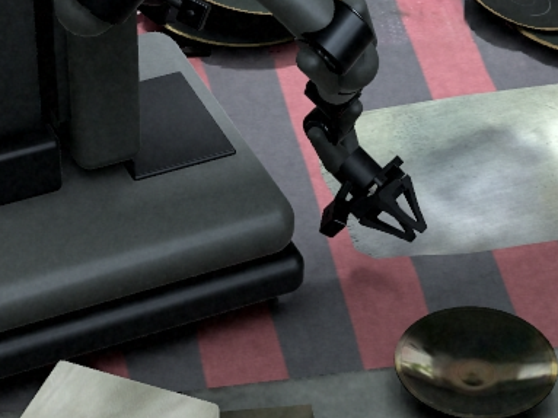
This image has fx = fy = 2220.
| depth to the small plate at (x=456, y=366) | 295 cm |
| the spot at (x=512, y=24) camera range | 353 cm |
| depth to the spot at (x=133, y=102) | 292 cm |
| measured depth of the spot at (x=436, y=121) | 341 cm |
